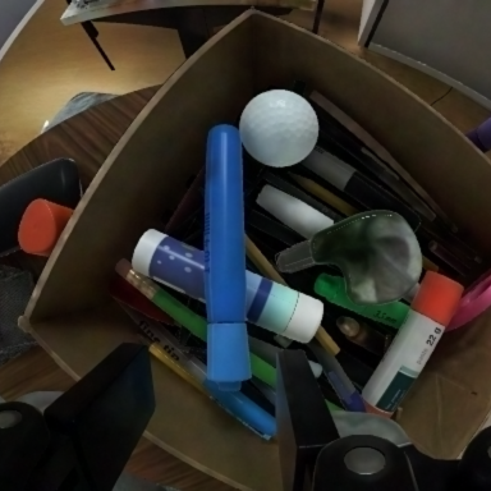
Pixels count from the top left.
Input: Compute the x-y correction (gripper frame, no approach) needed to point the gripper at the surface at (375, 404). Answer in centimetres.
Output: right 8.3, down 6.2
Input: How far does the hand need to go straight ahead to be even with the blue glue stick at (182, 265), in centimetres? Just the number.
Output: 6.0
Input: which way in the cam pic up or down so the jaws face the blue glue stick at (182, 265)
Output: up
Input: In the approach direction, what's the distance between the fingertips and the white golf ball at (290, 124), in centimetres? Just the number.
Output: 6.1
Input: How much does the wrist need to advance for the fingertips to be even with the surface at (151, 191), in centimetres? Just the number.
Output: 9.4
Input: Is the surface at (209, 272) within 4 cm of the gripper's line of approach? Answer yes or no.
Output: yes
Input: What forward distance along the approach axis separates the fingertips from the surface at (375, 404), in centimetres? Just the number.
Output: 7.2
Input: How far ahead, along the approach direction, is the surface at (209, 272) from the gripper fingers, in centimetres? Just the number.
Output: 4.5
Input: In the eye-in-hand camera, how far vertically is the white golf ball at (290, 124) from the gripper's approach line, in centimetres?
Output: up 9.0
